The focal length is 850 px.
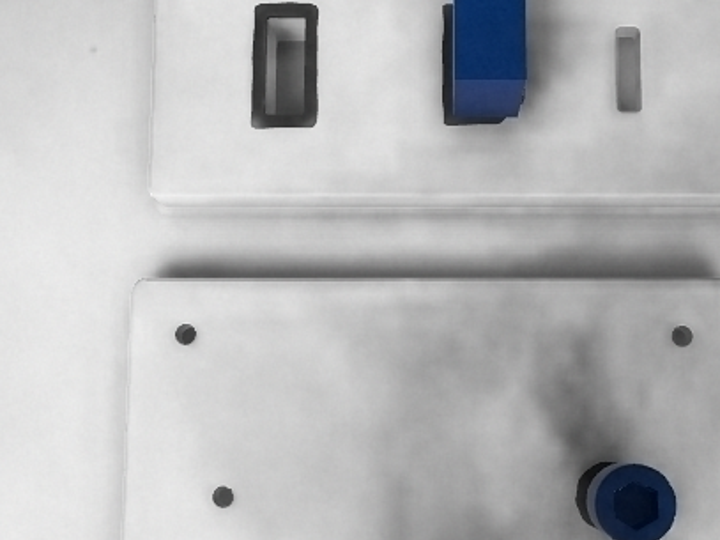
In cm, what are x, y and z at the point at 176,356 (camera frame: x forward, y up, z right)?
(15.7, -1.6, -3.3)

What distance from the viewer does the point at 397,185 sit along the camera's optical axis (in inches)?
6.29

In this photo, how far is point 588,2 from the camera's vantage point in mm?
164

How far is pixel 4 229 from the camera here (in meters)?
0.174

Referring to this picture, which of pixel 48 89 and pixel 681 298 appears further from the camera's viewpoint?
pixel 48 89

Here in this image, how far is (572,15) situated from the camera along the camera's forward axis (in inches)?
6.44

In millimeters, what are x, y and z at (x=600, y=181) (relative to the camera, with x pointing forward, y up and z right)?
(156, 16, 45)

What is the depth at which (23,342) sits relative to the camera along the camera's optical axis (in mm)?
169

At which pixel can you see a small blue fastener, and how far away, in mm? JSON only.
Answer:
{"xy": [625, 514], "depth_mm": 130}

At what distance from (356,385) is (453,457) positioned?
22mm

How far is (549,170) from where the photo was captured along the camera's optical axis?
0.517 ft

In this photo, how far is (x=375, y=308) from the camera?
6.12 inches

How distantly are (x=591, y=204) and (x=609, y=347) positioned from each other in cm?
2.9

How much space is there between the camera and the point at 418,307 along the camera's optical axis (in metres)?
0.155

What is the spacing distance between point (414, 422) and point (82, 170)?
3.24 inches

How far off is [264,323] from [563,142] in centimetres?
6.5
